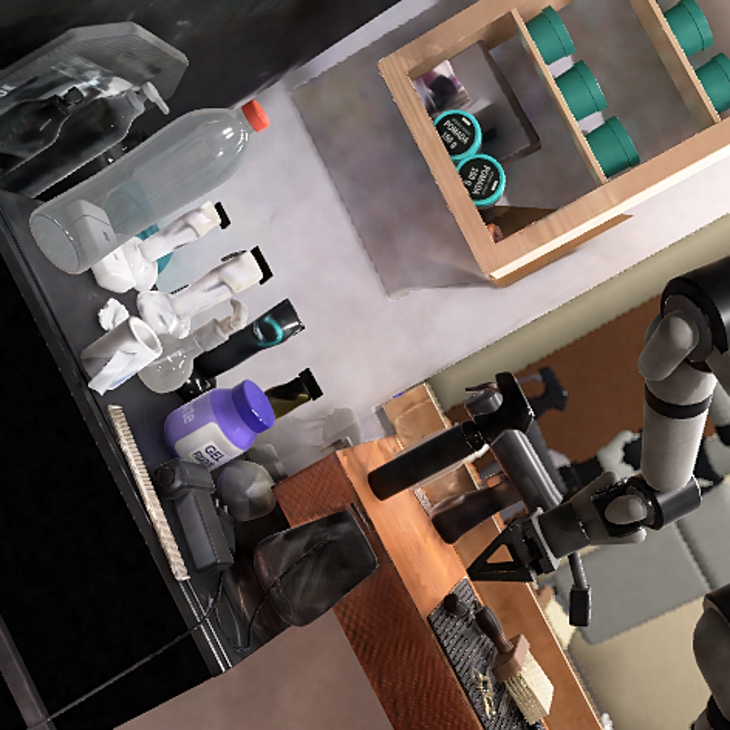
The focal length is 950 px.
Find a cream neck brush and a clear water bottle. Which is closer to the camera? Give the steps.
Cream neck brush: at (528, 675), depth ~ 123.5 cm
Clear water bottle: at (118, 217), depth ~ 111.1 cm
Depths: 111.1 < 123.5
Answer: clear water bottle
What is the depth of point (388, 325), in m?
1.450
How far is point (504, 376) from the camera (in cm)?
117.4
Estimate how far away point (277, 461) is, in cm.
146.4
